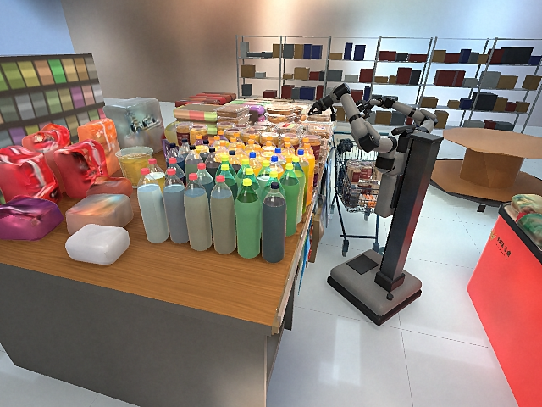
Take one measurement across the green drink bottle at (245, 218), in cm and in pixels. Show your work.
Physical size ≈ 8.9 cm
Endpoints: (236, 218), (259, 218)
Size in the image = 259 - 236 = 23 px
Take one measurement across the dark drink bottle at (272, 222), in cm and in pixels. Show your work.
Physical size ≈ 9.0 cm
Endpoints: (261, 222), (286, 222)
Size in the image = 286 - 261 = 25 px
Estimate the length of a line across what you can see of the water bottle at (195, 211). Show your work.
Physical size ≈ 9.1 cm
Endpoints: (185, 213), (209, 210)
Size in the image = sqrt((209 - 185)^2 + (213 - 210)^2) = 24 px
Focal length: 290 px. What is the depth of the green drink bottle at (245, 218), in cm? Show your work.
Depth = focal length * physical size / size in the image = 290 * 8.9 / 23 = 112.2 cm
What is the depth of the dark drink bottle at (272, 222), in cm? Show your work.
Depth = focal length * physical size / size in the image = 290 * 9.0 / 25 = 104.4 cm
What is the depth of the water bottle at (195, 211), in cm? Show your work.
Depth = focal length * physical size / size in the image = 290 * 9.1 / 24 = 110.0 cm
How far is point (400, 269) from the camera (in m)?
1.920
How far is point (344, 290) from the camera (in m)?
2.080
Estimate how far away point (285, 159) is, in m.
1.465
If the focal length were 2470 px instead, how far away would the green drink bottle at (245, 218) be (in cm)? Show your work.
Depth = focal length * physical size / size in the image = 2470 * 8.9 / 23 = 955.8 cm
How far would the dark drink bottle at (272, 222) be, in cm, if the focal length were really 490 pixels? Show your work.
Depth = focal length * physical size / size in the image = 490 * 9.0 / 25 = 176.4 cm
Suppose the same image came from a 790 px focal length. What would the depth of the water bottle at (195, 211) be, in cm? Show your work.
Depth = focal length * physical size / size in the image = 790 * 9.1 / 24 = 299.5 cm
